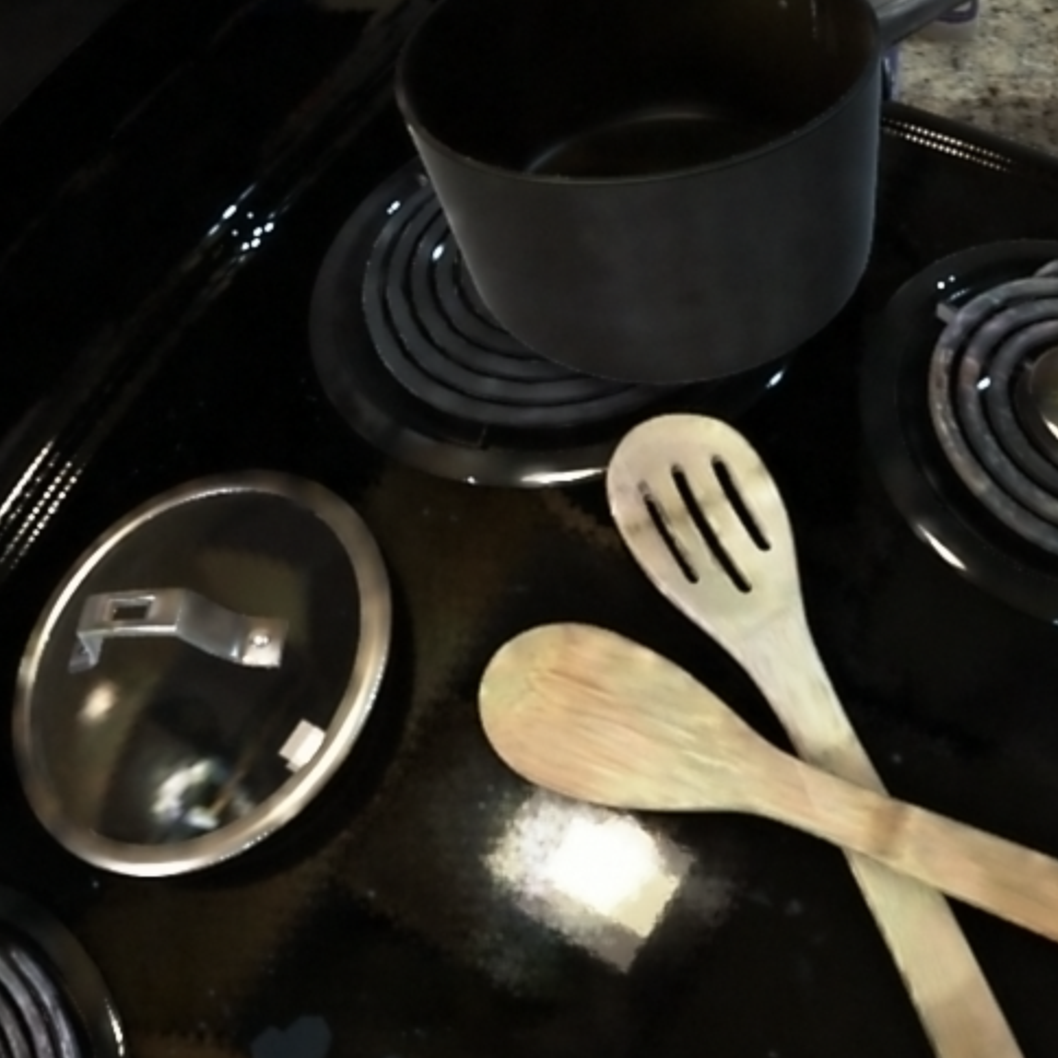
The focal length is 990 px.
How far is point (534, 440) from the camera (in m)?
0.433
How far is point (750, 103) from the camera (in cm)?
40.2
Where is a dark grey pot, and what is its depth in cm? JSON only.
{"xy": [613, 92], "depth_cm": 41.6}
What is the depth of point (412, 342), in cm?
41.2
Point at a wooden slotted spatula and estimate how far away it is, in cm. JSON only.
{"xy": [777, 630], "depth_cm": 32.8}
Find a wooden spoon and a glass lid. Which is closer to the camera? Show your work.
Wooden spoon: pixel (652, 722), depth ≈ 32.5 cm
Glass lid: pixel (267, 589), depth ≈ 37.4 cm
Comparison: 32.5 < 37.4
Answer: wooden spoon
